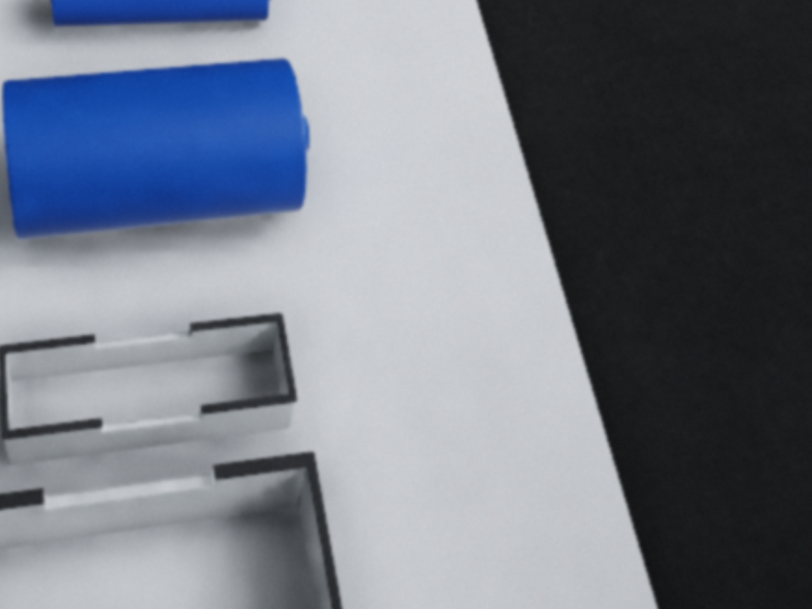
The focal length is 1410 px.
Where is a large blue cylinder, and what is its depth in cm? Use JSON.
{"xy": [125, 144], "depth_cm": 27.6}
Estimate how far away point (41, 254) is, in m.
0.294
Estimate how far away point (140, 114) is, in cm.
27.8
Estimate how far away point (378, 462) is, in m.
0.276
